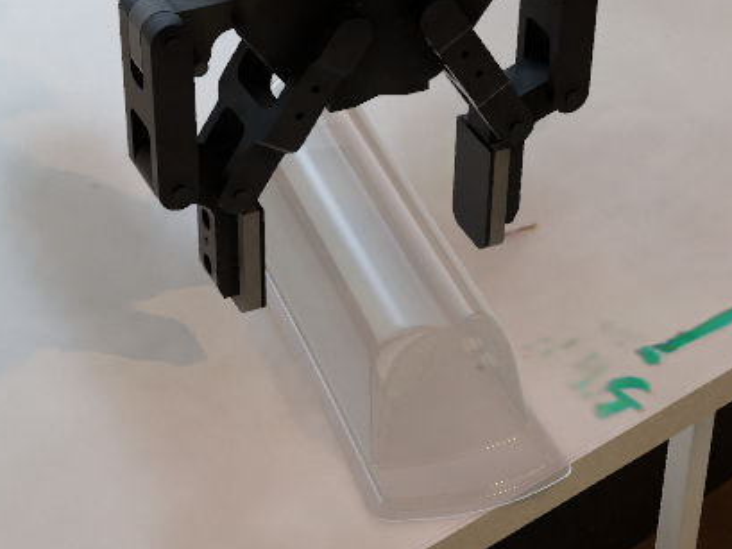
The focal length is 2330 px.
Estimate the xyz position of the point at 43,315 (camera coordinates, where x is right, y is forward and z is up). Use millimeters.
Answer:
(-99, 722, -13)

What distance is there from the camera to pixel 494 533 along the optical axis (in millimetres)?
662

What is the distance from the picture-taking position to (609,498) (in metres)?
1.640

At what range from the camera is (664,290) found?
737 mm

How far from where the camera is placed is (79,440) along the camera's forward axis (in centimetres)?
67.6

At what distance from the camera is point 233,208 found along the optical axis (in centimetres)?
65.7

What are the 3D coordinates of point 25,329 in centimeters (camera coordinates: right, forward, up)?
(-10.4, 71.6, -1.7)

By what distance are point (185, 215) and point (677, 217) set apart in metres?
0.162

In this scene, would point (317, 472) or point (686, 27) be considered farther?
point (686, 27)

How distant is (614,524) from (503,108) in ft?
3.349

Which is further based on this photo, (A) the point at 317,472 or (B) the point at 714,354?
(B) the point at 714,354

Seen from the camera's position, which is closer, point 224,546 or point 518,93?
point 224,546

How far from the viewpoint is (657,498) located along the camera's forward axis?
1.693 metres

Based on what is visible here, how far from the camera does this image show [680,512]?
1.521m

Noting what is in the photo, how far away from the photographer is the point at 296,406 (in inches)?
27.13

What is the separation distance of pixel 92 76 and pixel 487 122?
0.203m

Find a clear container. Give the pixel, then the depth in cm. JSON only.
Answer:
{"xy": [434, 394], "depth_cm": 65.6}

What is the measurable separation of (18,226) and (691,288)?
0.714ft
